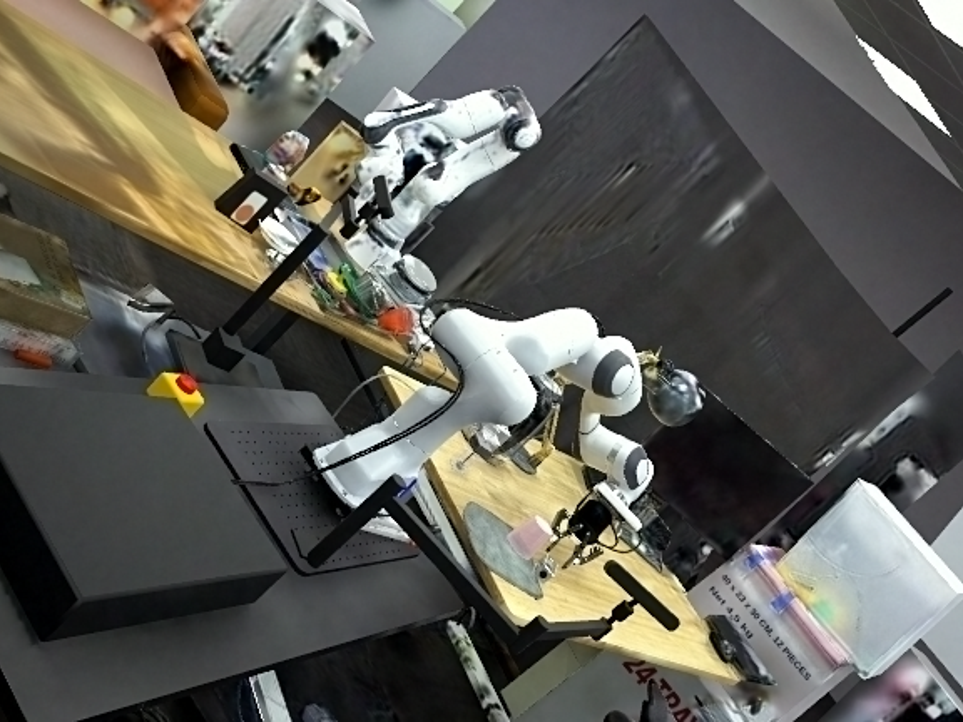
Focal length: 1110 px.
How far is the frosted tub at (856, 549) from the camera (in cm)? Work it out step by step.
Real size ≈ 42.2 cm
Edges: (816, 523), (919, 638)
Size in pixels = √((919 − 816)² + (638 − 523)²) = 154 px
Distance from the camera = focal length × real size ÷ size in pixels = 1110 × 42.2 ÷ 154 = 304.2 cm
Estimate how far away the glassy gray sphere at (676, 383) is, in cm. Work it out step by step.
Real size ≈ 13.5 cm
Edges: (647, 393), (697, 377)
Size in pixels = √((697 − 647)² + (393 − 377)²) = 52 px
Distance from the camera = focal length × real size ÷ size in pixels = 1110 × 13.5 ÷ 52 = 288.2 cm
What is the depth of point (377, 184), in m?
2.448
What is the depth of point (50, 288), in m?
2.934
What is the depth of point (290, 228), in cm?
316.6
